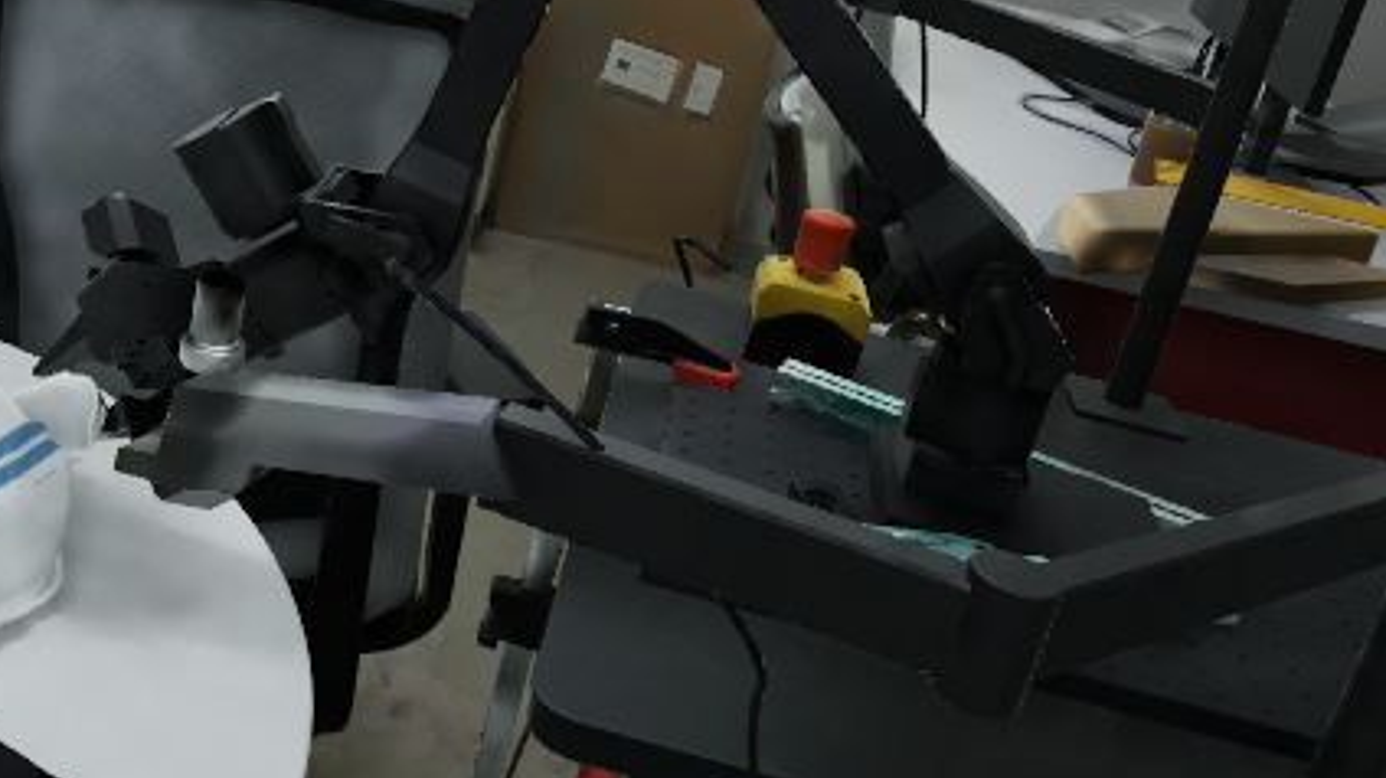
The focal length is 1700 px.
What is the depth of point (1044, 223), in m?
1.998
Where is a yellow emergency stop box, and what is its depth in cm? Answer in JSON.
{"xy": [799, 302], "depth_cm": 115.6}
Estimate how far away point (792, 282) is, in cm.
116.3
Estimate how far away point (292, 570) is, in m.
1.503
